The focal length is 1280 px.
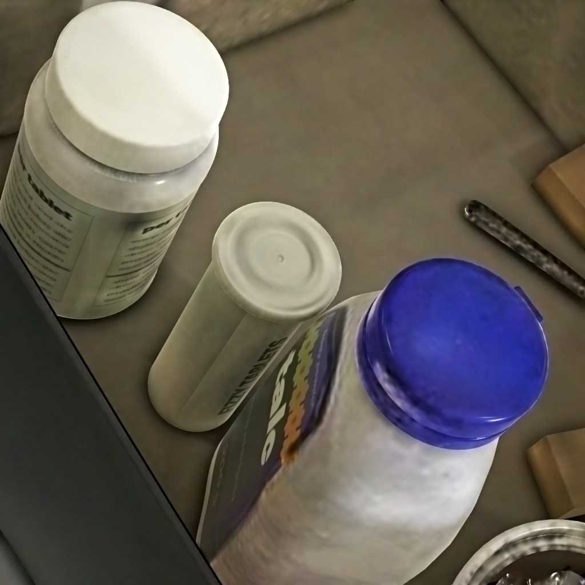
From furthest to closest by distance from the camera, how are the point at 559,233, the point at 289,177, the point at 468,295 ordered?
the point at 559,233, the point at 289,177, the point at 468,295

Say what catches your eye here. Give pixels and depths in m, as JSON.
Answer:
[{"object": "metal utensil", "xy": [523, 240], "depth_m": 0.469}]

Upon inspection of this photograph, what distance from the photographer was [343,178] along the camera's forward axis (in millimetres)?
462

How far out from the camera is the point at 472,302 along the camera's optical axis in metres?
0.28

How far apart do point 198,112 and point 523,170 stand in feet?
0.64

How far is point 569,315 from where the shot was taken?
1.533 feet

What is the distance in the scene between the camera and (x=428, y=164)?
0.48 metres

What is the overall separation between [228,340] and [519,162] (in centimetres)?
19.5

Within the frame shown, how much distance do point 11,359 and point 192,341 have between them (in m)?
0.07

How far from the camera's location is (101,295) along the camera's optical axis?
0.39m

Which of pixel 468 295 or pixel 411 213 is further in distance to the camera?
pixel 411 213

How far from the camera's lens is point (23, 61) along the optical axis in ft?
1.28

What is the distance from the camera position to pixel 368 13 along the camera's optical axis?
50.5cm

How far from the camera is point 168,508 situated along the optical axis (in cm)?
26.0

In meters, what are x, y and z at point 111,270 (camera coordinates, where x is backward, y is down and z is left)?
(-0.372, -0.006, 0.053)

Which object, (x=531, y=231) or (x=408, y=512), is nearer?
(x=408, y=512)

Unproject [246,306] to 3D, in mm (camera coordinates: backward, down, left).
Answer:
(-322, 4, 12)

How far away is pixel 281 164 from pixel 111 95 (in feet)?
0.45
